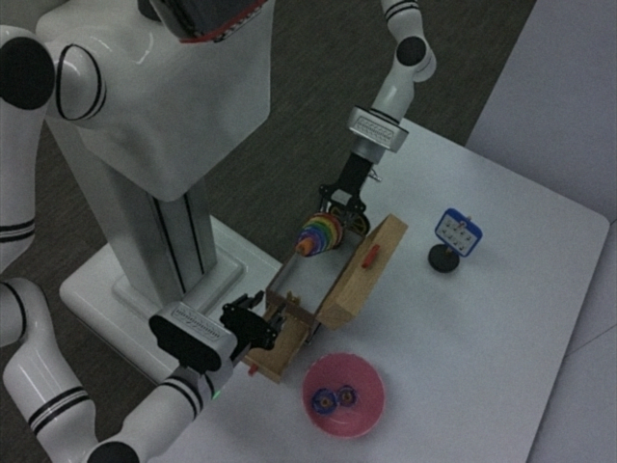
sensor-to-rectangular board at [449, 223] distance: 1026mm
dist the rectangular board at [449, 223] to the surface at [157, 221]: 620mm
farther from lens, the music stand at [436, 258] or the surface at [36, 268]: the surface at [36, 268]
depth to the surface at [541, 354]: 1037mm
